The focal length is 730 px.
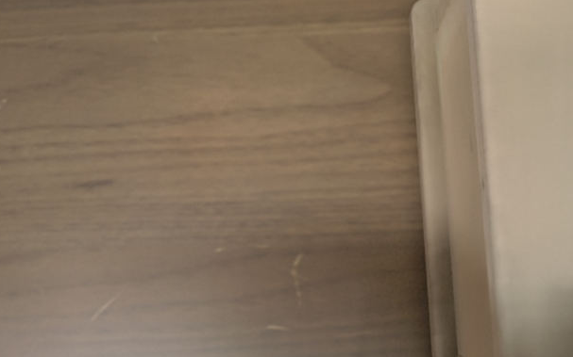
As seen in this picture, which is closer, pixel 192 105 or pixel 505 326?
pixel 505 326

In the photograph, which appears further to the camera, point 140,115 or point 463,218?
point 140,115

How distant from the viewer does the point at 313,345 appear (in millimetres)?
269

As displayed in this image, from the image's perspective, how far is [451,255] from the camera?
0.26 metres

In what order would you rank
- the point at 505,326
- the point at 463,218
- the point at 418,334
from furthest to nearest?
the point at 418,334
the point at 463,218
the point at 505,326

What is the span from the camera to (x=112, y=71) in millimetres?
288

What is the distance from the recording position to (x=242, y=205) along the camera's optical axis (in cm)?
27.8

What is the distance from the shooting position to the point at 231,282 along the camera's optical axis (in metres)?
0.27

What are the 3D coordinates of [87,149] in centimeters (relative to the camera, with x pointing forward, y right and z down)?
(28.3, -7.7, -1.1)

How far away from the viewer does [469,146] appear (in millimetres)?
222

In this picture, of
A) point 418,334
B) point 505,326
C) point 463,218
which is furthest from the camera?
point 418,334

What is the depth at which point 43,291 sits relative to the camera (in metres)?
0.28

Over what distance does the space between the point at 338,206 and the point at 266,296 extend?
4.3 cm

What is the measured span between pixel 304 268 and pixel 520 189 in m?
0.12

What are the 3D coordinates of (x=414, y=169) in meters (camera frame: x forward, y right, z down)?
(0.277, 0.049, -0.004)

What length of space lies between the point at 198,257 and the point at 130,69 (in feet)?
0.26

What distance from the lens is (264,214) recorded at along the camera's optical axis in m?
0.28

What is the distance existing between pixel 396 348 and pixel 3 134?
0.17m

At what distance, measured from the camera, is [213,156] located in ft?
0.92

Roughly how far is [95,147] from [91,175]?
11mm

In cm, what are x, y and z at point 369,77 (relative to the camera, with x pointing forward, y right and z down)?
(28.3, 3.2, -3.9)

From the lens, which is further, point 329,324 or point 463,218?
point 329,324

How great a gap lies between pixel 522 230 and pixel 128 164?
0.17 m
